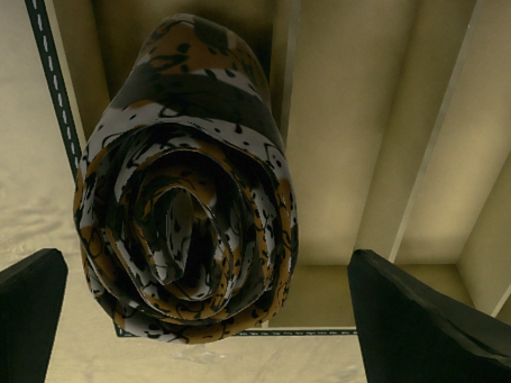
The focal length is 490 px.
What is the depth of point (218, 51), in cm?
14.8
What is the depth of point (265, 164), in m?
0.132
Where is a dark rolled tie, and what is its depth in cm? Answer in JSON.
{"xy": [206, 122], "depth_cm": 12.2}
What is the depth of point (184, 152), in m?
0.140
